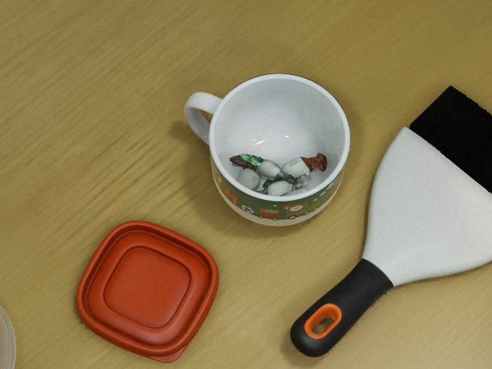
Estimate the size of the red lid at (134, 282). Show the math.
Physical size ≈ 11.4 cm
Opposite edges: (89, 260), (205, 318)
Size in pixels = √((205 - 89)² + (318 - 260)²) = 130 px
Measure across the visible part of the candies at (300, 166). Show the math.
Physical size ≈ 4.0 cm
Opposite edges: (283, 171), (326, 160)
Size in pixels = √((326 - 283)² + (171 - 160)²) = 44 px
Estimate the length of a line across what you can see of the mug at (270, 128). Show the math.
Physical size ≈ 13.1 cm
Opposite edges: (248, 79), (311, 216)
Size in pixels = √((311 - 248)² + (216 - 79)²) = 151 px
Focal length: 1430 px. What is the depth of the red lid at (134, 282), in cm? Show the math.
Depth = focal length · physical size / size in pixels = 1430 · 11.4 / 130 = 125.4 cm
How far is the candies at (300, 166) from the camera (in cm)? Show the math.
Depth = focal length · physical size / size in pixels = 1430 · 4.0 / 44 = 130.0 cm
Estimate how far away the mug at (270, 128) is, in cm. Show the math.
Depth = focal length · physical size / size in pixels = 1430 · 13.1 / 151 = 124.1 cm
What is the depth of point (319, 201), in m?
1.224
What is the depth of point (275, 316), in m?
1.247
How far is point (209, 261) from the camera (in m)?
1.251
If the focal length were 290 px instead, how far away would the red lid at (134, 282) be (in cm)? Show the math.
Depth = focal length · physical size / size in pixels = 290 · 11.4 / 130 = 25.4 cm
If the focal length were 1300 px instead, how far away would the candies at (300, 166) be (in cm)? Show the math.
Depth = focal length · physical size / size in pixels = 1300 · 4.0 / 44 = 118.2 cm
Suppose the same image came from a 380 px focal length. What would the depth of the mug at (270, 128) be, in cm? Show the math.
Depth = focal length · physical size / size in pixels = 380 · 13.1 / 151 = 33.0 cm
